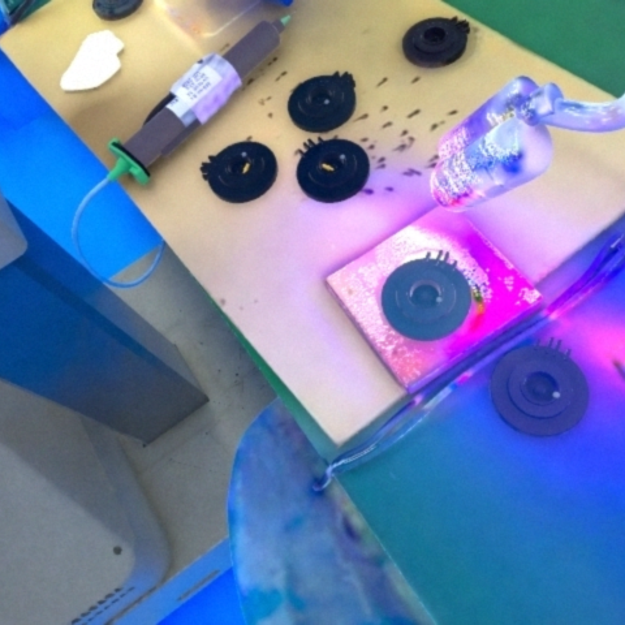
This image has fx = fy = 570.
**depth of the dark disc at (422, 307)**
33.7 centimeters.

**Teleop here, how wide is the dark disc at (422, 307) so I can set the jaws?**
About 5.4 centimeters, judging by the image.

